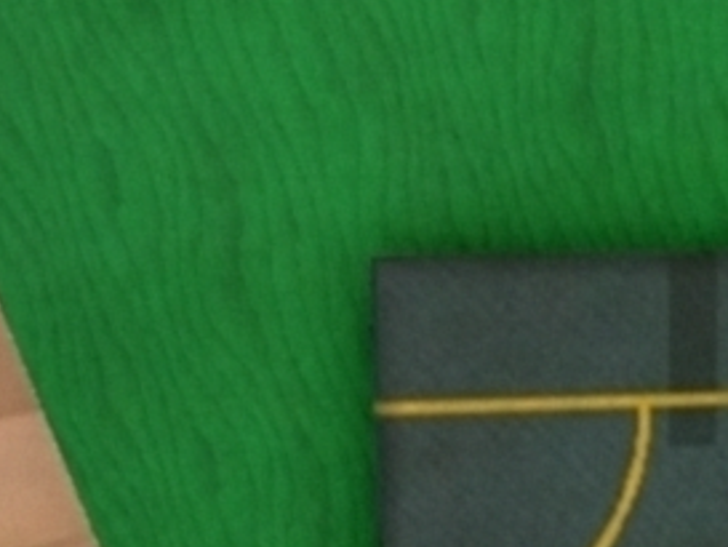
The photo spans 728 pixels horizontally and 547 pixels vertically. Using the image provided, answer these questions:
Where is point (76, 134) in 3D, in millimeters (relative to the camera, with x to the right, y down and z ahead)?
(-56, -28, 170)

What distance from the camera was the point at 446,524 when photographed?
164 millimetres

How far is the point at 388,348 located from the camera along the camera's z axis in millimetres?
162

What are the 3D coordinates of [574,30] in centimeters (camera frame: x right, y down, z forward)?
(4.3, -5.0, 16.1)

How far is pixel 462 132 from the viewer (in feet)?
0.545

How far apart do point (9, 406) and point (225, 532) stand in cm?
13.0

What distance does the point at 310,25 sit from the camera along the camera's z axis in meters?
0.164

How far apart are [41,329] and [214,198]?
0.148ft

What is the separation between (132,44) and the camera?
0.167 meters

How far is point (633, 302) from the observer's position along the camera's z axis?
0.518 feet

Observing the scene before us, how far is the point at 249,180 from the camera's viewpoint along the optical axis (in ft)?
0.558

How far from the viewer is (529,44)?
162mm

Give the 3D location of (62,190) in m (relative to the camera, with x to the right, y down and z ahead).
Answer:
(-0.059, -0.017, 0.172)

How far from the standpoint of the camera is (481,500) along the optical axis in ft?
0.534
